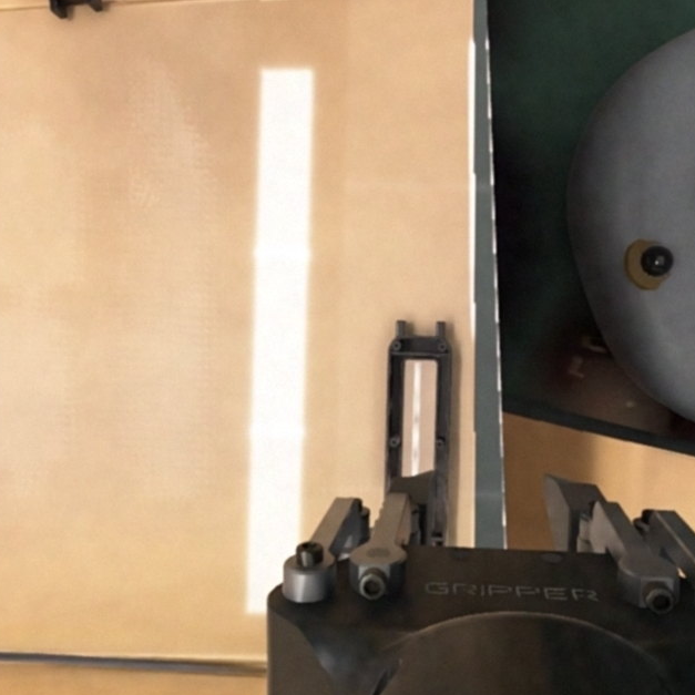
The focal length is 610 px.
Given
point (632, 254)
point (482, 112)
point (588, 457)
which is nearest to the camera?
point (482, 112)

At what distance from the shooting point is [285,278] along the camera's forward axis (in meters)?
0.325

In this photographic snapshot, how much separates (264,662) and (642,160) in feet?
2.285

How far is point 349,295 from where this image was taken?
0.318 metres

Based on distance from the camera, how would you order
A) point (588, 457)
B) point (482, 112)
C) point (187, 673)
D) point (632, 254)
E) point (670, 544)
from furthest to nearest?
point (632, 254)
point (588, 457)
point (187, 673)
point (482, 112)
point (670, 544)

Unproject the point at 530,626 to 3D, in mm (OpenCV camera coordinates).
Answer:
(25, 38, 82)

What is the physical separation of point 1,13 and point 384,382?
0.939ft

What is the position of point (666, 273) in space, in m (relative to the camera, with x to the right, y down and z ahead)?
(0.398, -0.093, 0.719)

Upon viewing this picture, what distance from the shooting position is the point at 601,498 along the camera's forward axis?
0.172 m

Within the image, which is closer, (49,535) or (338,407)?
(338,407)

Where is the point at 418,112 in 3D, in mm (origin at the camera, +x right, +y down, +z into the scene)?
(37, -120, 308)

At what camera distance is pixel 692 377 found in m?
0.728

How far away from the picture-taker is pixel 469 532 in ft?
1.011

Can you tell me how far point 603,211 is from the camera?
0.754m

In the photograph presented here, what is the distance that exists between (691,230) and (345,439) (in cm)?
61.2

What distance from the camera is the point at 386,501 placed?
150mm

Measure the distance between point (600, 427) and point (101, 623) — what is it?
0.729m

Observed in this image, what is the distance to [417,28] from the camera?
1.009ft

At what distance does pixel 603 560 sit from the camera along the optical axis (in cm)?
12.8

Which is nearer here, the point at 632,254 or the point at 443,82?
the point at 443,82

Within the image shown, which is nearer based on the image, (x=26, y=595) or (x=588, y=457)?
(x=26, y=595)

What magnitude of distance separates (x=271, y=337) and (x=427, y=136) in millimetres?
131

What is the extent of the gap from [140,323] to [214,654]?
0.179m
